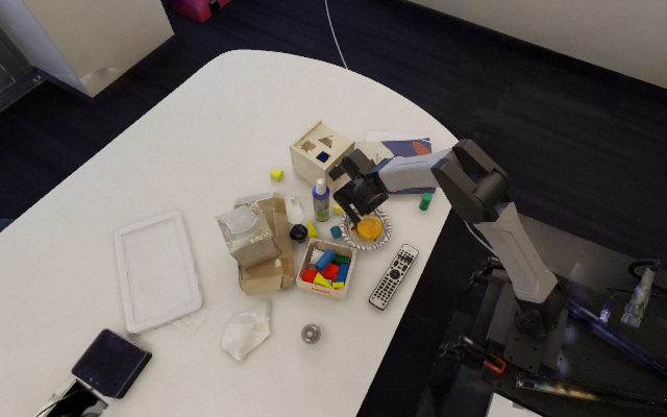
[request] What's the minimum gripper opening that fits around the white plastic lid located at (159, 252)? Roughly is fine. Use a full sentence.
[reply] In reality, the white plastic lid located at (159, 252) is 21 cm wide.
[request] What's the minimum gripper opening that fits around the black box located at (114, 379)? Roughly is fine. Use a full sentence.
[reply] In reality, the black box located at (114, 379) is 14 cm wide.
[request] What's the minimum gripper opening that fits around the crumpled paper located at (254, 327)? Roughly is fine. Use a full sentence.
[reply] In reality, the crumpled paper located at (254, 327) is 9 cm wide.
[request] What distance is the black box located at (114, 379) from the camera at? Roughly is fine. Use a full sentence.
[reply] In camera coordinates, the black box located at (114, 379) has a depth of 90 cm.
